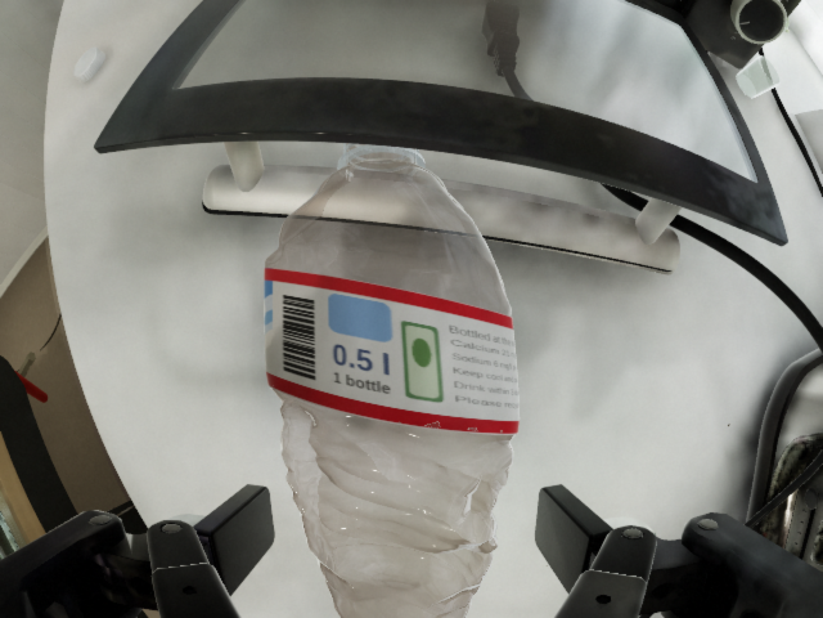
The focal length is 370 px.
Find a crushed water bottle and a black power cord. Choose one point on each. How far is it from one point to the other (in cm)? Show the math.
Crushed water bottle: at (416, 350), depth ≈ 9.7 cm
Black power cord: at (805, 313), depth ≈ 8.1 cm
Offset across the image ≈ 14.8 cm
Depth offset = 9.7 - 8.1 = 1.6 cm
Straight-line distance = √(offset across the image² + depth offset²) = √(14.8² + 1.6²) = 14.9 cm
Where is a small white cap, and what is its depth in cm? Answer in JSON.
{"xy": [94, 63], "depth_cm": 15.4}
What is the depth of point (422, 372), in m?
0.095
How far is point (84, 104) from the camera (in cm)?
15.9
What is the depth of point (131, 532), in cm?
33.1
